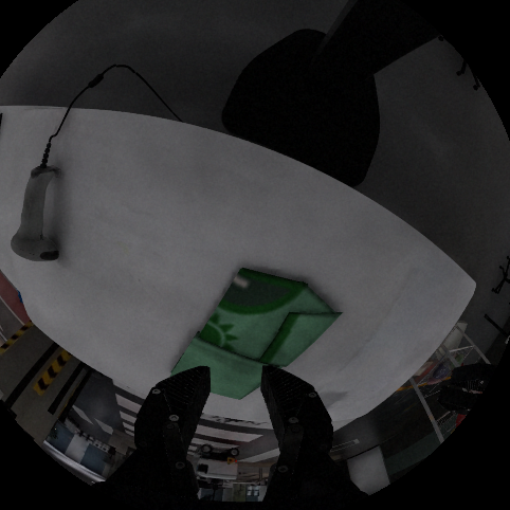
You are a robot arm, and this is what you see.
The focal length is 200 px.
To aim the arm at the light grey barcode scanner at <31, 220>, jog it 12 in to the left and 6 in up.
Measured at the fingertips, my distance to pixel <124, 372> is 16 in.
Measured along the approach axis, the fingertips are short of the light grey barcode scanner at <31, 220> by 1 in.
